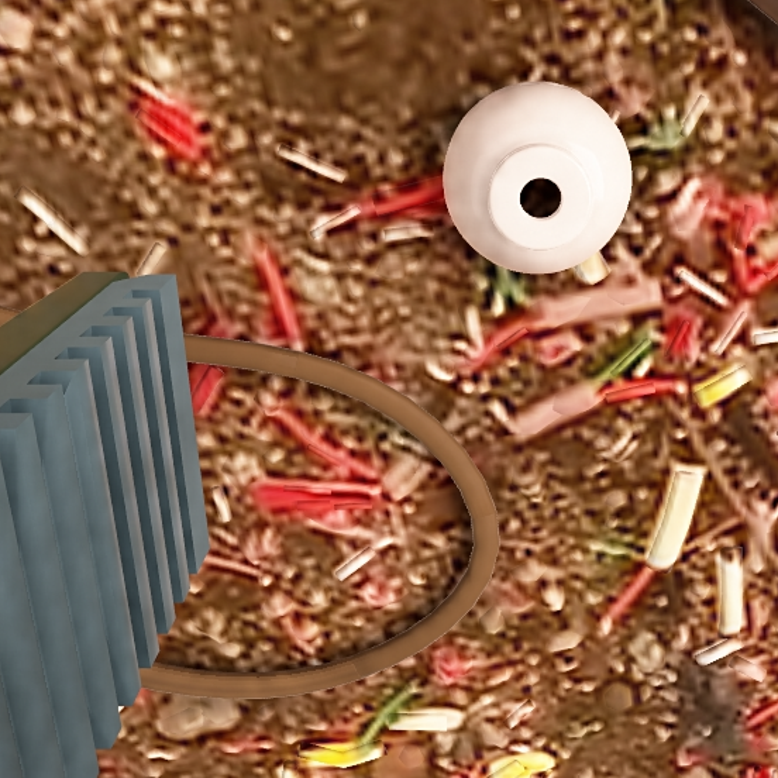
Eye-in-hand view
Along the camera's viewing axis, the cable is 0.229 m out.
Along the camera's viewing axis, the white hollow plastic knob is 0.176 m out.
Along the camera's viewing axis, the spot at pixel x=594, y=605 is 0.229 m out.
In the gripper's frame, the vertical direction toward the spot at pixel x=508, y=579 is down.
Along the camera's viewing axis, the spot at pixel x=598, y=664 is 0.236 m out.
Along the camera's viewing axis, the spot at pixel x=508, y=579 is 0.227 m out.
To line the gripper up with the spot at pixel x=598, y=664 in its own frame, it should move 0.021 m right and 0.115 m down.
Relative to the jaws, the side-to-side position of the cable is 0.061 m left.
